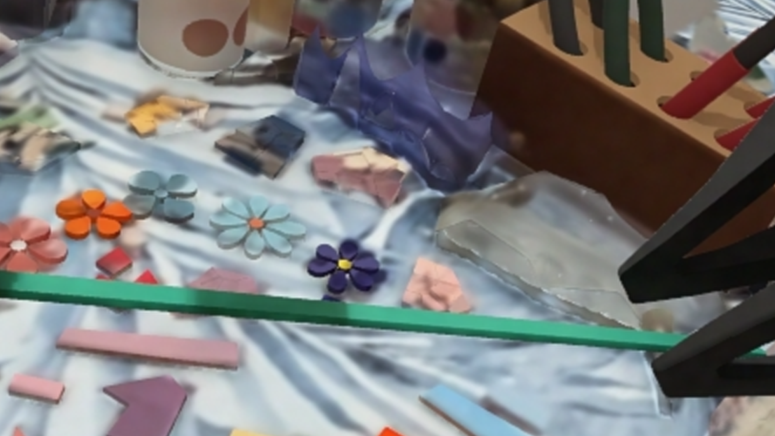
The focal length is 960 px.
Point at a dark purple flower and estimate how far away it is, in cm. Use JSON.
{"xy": [363, 278], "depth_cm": 44.9}
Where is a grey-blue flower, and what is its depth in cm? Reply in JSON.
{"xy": [173, 215], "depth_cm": 44.3}
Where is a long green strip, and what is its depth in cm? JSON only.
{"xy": [187, 304], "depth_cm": 21.7}
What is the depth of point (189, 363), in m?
0.39
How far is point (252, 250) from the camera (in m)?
0.44
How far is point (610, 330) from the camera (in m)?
0.26
